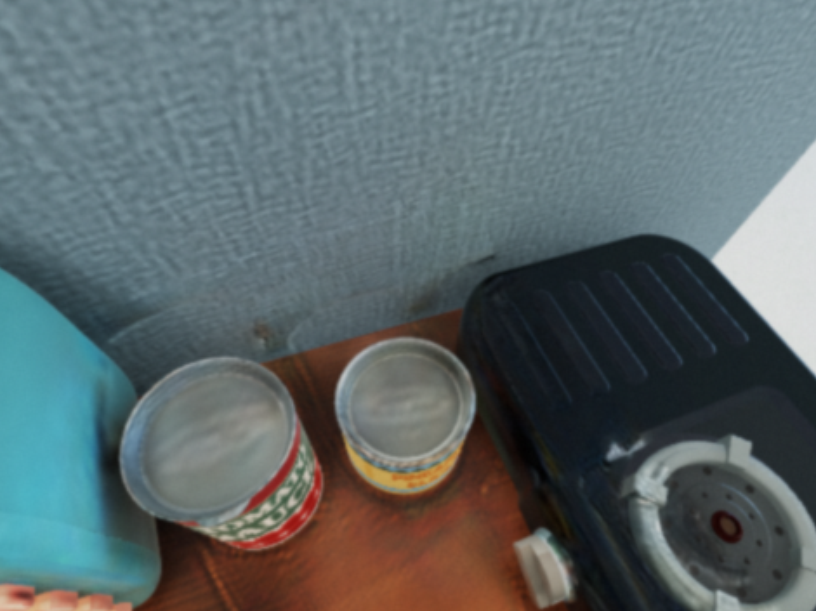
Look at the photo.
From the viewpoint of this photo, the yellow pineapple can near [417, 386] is 22.7 cm away.
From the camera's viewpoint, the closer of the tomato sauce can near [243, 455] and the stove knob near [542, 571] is the tomato sauce can.
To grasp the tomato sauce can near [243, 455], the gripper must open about 9.1 cm.
